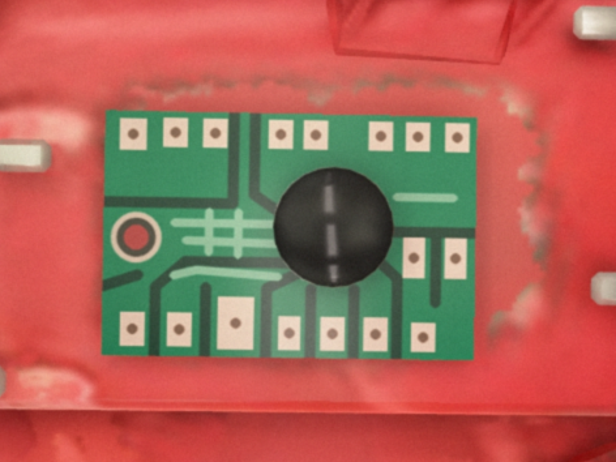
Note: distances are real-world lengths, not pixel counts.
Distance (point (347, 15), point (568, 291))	0.032 m
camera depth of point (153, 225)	0.079 m
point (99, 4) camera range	0.084 m
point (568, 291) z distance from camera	0.081 m
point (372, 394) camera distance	0.081 m
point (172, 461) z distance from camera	0.094 m
